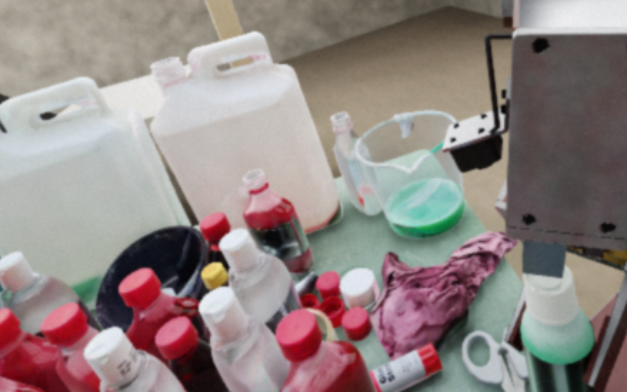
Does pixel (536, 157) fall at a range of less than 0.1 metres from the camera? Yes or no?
No.

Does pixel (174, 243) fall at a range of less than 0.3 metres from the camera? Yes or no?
No.

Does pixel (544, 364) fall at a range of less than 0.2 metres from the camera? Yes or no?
No.

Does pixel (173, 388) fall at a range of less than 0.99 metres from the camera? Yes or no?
Yes.

